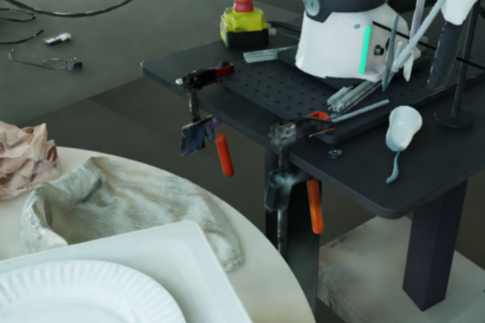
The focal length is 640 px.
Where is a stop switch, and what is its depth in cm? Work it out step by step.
Location: (234, 27)
Endpoints: (222, 40), (263, 12)
Apparent size = √((263 - 222)² + (40 - 12)²) = 50 px
Real size ≈ 9.4 cm
Distance from the camera = focal length × real size / apparent size = 640 × 9.4 / 50 = 120.3 cm
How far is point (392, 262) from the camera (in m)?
1.674
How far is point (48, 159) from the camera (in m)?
1.001
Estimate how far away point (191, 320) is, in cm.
56.1
